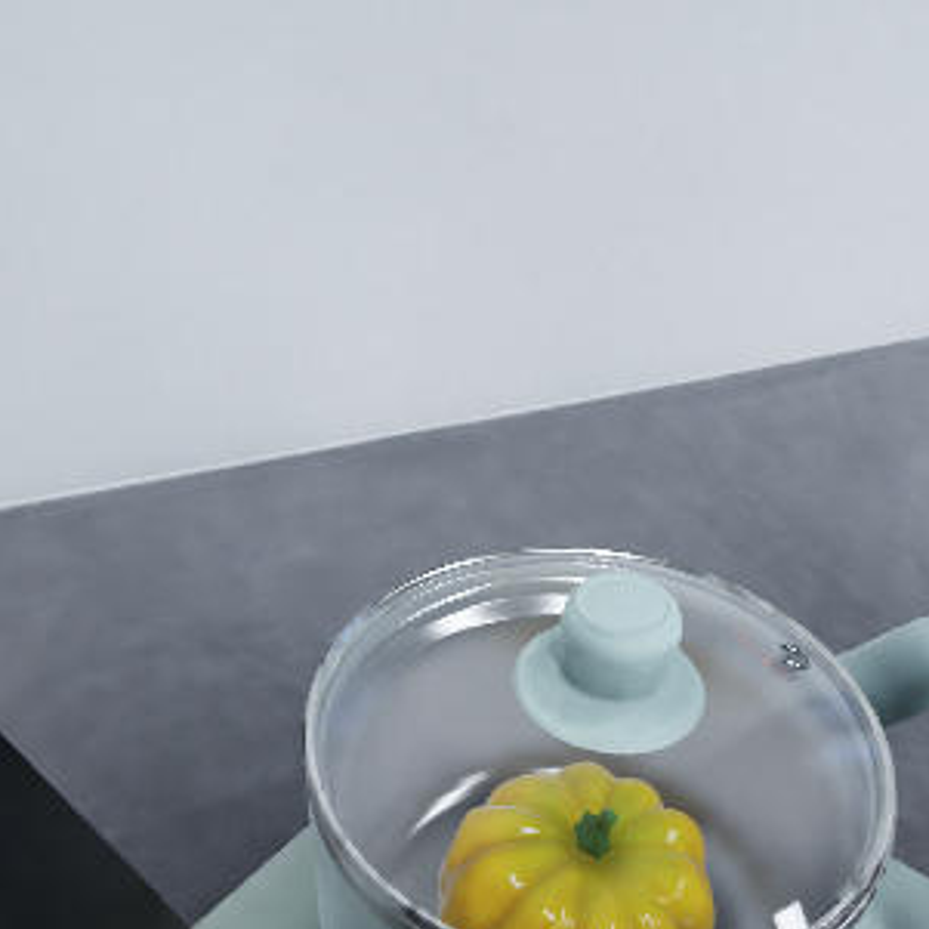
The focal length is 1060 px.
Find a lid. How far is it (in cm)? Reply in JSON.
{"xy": [541, 807], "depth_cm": 24.6}
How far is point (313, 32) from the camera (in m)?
0.52
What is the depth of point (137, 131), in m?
0.50
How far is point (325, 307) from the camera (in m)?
0.60
